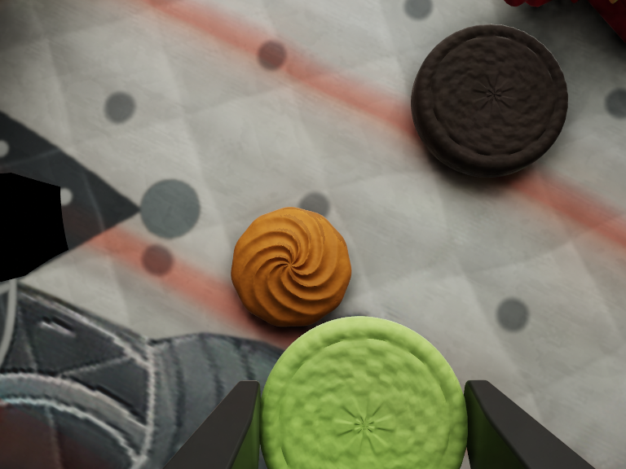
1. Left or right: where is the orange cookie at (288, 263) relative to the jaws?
left
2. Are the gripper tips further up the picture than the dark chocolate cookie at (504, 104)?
no
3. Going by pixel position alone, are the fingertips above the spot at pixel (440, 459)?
yes
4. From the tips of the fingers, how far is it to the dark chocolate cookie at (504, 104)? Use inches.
3.7 in
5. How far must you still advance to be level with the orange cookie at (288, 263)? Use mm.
44 mm
